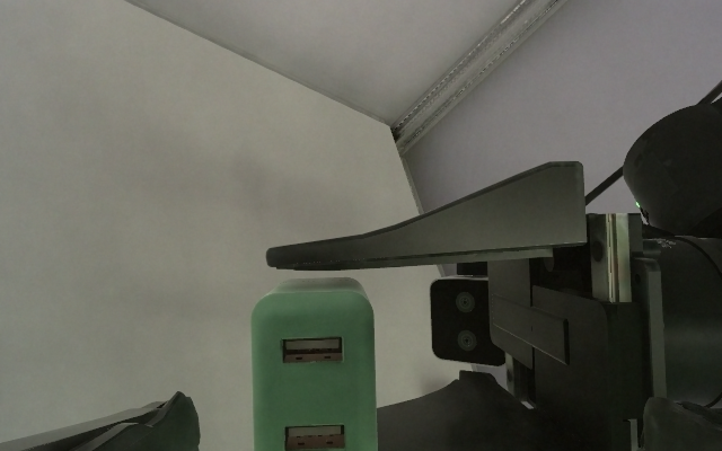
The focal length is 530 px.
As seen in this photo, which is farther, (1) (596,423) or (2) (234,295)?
(2) (234,295)

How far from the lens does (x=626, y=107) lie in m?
0.519

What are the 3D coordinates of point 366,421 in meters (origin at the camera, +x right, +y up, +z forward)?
(0.001, -0.040, 0.109)

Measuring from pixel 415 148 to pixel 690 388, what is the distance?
60.1 centimetres

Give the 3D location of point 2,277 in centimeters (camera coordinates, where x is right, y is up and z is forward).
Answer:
(-18.8, -2.8, 27.8)

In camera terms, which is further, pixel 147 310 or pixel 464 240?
pixel 147 310

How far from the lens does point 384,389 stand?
0.411 metres

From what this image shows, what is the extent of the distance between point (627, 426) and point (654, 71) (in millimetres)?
474

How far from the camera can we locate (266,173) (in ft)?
1.531

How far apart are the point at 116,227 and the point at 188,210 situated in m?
0.057

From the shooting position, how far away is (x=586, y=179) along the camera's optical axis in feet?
1.755

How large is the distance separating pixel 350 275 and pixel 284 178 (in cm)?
10.6

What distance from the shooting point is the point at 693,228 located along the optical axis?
0.677 feet

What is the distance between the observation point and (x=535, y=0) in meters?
0.586

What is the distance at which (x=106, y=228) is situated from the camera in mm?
334

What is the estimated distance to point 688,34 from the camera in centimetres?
48.9

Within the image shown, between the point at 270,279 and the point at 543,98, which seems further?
the point at 543,98
